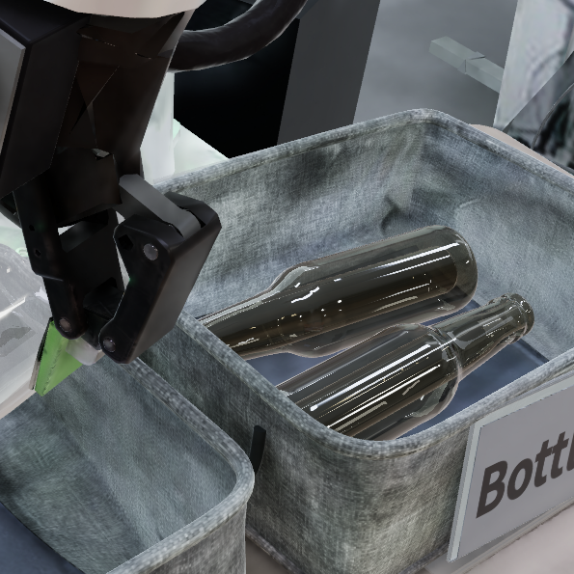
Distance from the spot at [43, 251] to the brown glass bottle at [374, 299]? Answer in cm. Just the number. 32.8
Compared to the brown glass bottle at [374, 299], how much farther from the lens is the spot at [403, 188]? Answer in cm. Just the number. 12.5
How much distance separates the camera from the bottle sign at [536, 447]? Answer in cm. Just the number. 65.9
